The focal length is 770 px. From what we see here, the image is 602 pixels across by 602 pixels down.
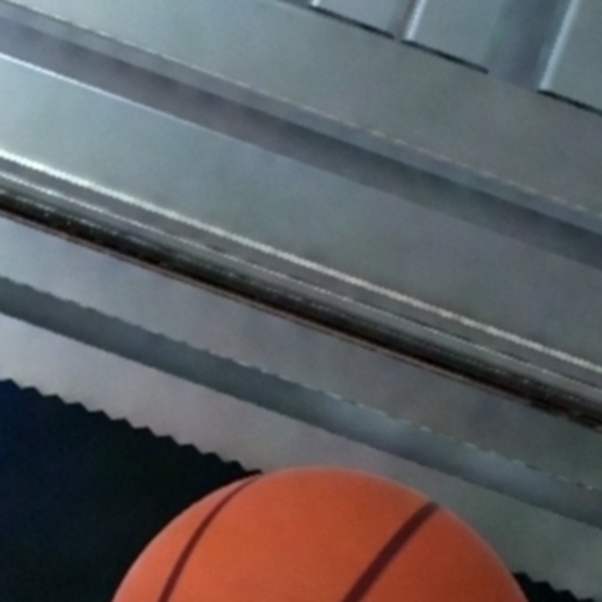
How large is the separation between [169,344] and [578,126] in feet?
0.384

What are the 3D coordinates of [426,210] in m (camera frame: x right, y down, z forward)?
(0.020, -0.014, 0.127)

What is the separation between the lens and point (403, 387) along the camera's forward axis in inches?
7.83

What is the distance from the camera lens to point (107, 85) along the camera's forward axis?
0.453 feet

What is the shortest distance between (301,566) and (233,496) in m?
0.018

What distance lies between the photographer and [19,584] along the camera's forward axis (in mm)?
187

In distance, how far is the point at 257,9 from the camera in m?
0.128

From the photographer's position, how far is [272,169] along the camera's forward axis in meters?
0.126

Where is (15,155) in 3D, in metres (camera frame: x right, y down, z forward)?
(-0.046, -0.023, 0.124)

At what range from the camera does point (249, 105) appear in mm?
139

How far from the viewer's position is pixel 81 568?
0.189 meters

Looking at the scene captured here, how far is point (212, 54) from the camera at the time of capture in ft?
0.418

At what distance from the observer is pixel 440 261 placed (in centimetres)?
12.7

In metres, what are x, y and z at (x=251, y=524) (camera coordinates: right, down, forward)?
(-0.006, 0.027, 0.091)
